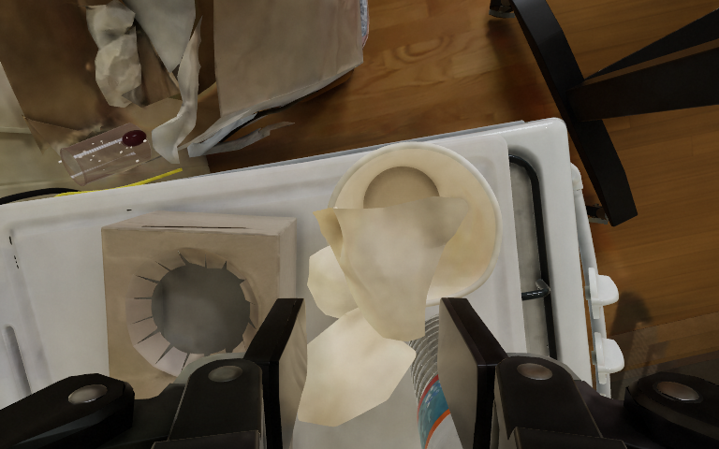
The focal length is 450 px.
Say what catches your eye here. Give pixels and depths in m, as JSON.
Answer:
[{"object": "burner grate", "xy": [540, 284], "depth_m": 0.381}, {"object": "plastic cup", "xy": [124, 147], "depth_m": 0.509}, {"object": "crumpled tissue", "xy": [101, 21], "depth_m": 0.497}, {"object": "white paper", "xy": [172, 42], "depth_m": 0.492}]

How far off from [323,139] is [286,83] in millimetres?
751

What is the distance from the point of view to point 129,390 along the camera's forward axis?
0.068 m

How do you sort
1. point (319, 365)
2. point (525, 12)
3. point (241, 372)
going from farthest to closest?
point (525, 12) → point (319, 365) → point (241, 372)

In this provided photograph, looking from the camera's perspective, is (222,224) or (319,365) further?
(222,224)

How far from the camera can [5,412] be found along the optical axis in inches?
2.40

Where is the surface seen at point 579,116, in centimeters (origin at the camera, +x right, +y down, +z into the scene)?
(53.1, -26.2, 109.8)

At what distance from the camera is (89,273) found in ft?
1.177

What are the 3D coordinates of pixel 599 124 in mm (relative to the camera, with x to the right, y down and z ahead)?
(591, -245, 1116)

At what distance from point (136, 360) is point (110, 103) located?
1.325 feet

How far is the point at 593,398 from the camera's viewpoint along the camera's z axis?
7.4 centimetres

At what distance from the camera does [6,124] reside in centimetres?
54.8

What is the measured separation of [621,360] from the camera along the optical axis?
1.460 ft

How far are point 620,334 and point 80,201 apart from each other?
1.476m

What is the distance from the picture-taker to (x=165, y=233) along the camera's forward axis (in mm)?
272

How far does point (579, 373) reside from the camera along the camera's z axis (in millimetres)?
406

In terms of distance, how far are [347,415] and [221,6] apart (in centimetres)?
38.9

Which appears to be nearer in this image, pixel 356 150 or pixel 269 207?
pixel 269 207
